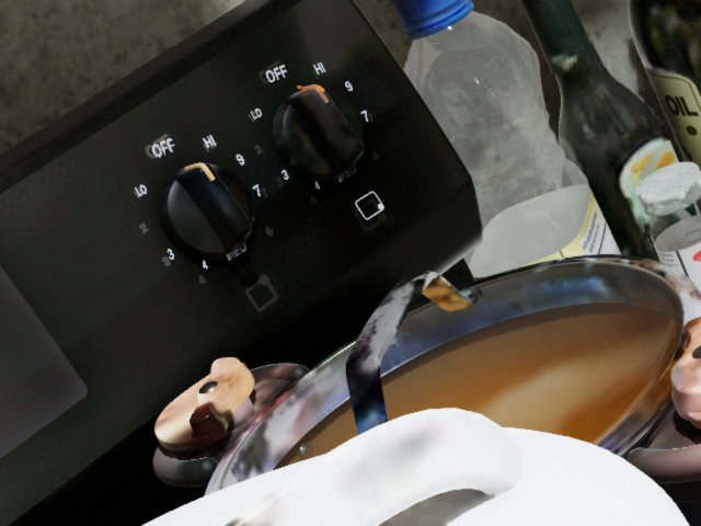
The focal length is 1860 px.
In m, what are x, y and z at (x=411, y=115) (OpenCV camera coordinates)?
(0.032, -0.078, 0.985)

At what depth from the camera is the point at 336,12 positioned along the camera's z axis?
98.0 centimetres

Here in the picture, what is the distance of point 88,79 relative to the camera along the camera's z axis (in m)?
1.028

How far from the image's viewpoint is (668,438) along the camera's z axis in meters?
0.659

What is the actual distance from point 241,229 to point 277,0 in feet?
0.472

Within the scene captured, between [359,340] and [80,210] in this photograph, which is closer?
[359,340]

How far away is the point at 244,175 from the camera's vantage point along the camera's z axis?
0.935 meters

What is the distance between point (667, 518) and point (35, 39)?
0.654m

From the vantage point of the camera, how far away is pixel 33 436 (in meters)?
0.861

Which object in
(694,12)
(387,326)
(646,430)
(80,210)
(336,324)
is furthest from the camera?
(694,12)

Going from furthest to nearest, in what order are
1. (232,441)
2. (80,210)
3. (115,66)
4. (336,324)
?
(115,66), (336,324), (80,210), (232,441)

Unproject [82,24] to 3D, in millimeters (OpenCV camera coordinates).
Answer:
(-148, -132, 1025)

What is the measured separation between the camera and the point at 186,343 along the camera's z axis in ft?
2.966

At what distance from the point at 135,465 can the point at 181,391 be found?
41mm

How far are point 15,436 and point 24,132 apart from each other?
0.214 meters

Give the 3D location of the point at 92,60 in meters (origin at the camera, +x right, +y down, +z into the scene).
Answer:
(-0.143, -0.112, 1.029)

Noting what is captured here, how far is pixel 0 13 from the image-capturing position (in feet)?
3.272

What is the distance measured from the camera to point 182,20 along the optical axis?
1.061 meters

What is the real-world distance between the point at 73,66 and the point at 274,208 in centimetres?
16.3

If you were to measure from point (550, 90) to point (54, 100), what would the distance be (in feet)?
1.173

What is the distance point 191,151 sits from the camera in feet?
3.035

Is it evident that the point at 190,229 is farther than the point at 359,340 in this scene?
Yes

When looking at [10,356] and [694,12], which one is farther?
[694,12]
